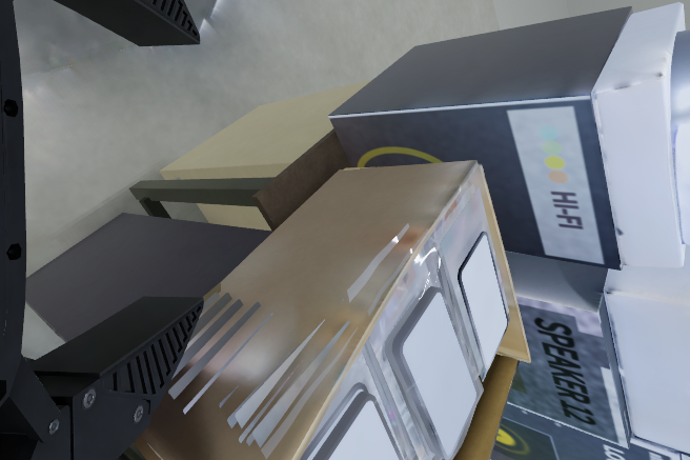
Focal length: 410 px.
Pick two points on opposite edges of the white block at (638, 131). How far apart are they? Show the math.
Physical span ≈ 32.8 cm
Edge pixels: (638, 11), (638, 266)
Span in the image = 266 − 11 = 255 px
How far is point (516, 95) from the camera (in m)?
0.471
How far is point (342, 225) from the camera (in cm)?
45.6
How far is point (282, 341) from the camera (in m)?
0.326
